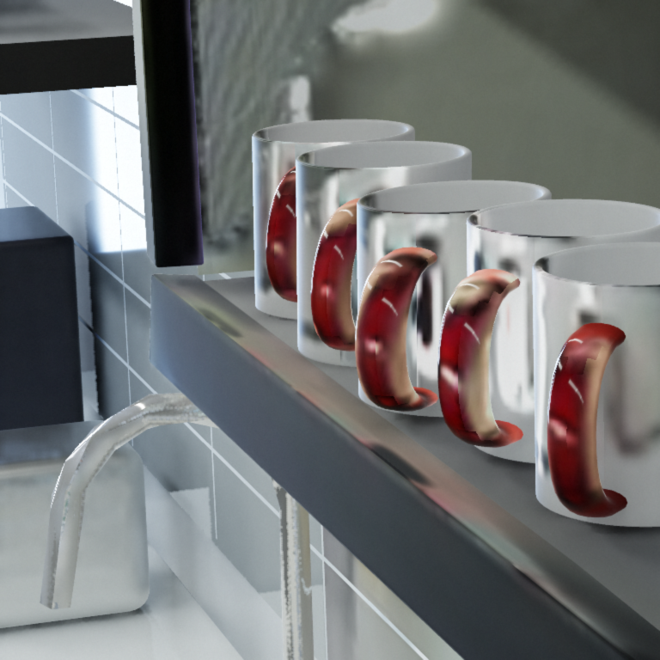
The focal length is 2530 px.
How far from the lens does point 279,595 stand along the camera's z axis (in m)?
2.488

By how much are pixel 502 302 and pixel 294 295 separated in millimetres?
252

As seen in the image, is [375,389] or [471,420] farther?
[375,389]

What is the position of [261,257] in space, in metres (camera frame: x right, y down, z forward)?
(-0.034, -0.037, 1.274)

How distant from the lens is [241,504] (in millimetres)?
2597

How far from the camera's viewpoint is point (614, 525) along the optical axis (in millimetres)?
920

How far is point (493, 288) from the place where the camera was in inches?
38.32

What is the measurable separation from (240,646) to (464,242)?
1666 mm

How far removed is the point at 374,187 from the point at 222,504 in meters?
1.562

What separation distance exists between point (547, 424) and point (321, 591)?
1468mm

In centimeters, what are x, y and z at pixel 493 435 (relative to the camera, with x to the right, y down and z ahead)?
(6.3, 4.1, 97.8)

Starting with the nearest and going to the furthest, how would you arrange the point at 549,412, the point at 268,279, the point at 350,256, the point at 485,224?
the point at 549,412
the point at 485,224
the point at 350,256
the point at 268,279

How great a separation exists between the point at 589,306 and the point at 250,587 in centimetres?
173.1

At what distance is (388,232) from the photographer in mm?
1068

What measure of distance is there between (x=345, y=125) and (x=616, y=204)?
0.968 ft

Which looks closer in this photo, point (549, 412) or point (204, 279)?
point (549, 412)

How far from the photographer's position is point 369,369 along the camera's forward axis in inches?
41.06

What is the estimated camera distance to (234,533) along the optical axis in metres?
2.642

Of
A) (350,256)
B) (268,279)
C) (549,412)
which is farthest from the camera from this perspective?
(268,279)

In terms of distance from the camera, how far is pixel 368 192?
1.145 metres

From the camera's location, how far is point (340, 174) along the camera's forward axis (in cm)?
114.8

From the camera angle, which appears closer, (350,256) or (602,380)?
(602,380)

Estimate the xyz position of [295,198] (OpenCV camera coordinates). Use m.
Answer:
(-0.017, -0.063, 1.215)
